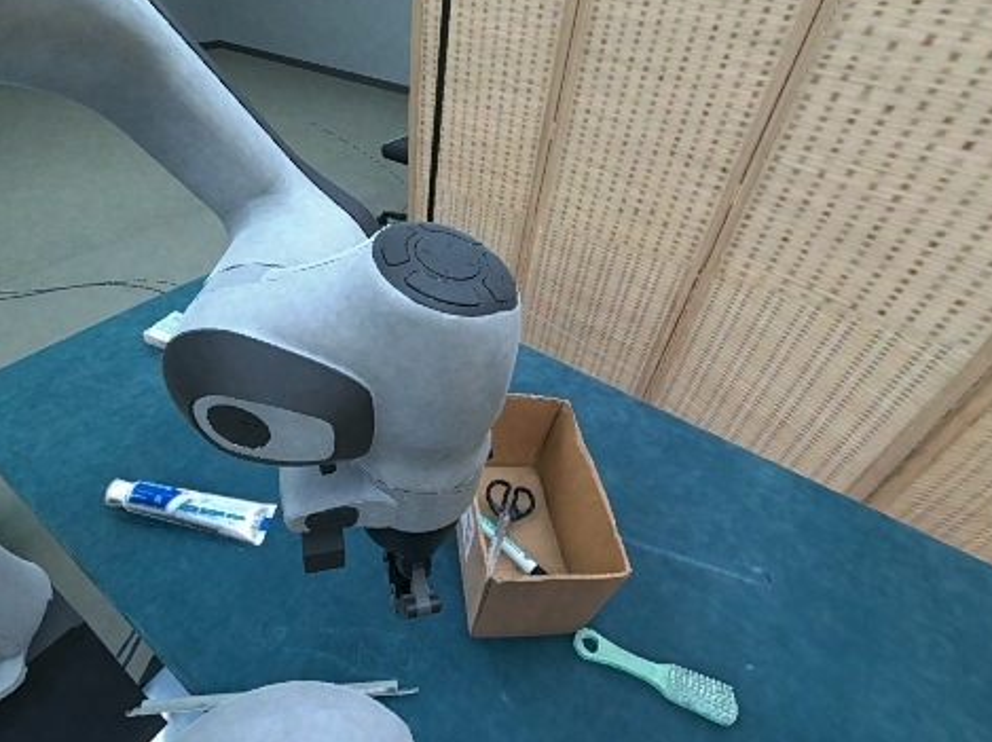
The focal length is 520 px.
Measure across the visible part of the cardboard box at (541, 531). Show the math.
True size ~ 27.6 cm
Endpoints: (524, 393), (554, 634)
Size in pixels = sqrt((554 - 524)**2 + (634 - 393)**2) = 243 px
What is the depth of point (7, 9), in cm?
19.1
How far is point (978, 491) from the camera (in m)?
1.054
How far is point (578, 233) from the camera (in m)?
1.503
